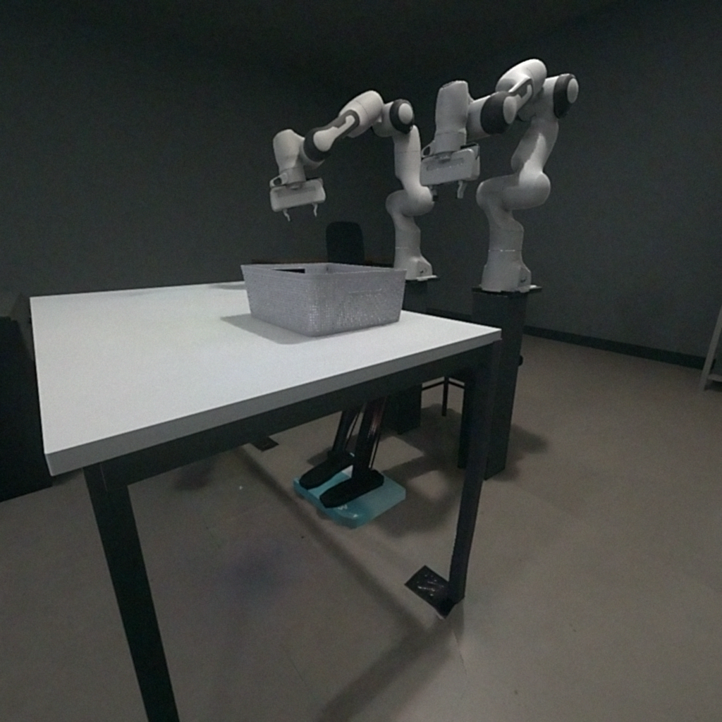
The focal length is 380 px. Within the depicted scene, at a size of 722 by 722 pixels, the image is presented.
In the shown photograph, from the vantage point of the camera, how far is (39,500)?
1461mm

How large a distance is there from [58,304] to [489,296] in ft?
4.669

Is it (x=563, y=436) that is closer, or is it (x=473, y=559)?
(x=473, y=559)

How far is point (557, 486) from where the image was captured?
1.540 metres

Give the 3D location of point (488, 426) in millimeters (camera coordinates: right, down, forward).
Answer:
(305, 157, 911)

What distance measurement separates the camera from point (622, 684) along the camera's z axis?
857mm

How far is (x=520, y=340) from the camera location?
1472 millimetres

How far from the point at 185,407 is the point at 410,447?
147.7 centimetres

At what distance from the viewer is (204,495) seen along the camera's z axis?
1.491 metres

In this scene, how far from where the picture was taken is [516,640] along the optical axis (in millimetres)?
951

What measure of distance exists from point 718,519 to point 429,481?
1.015 meters

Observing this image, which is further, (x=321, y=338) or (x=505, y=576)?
(x=505, y=576)

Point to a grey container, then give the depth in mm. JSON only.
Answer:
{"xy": [345, 300], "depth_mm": 804}

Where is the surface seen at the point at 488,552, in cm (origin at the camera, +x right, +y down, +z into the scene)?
(40.7, 60.9, 121.7)

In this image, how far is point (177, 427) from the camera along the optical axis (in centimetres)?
44.1

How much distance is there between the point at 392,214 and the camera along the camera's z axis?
172.8 centimetres

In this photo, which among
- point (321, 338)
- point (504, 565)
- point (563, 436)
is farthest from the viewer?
point (563, 436)

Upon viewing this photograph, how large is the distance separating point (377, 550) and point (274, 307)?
2.781 ft
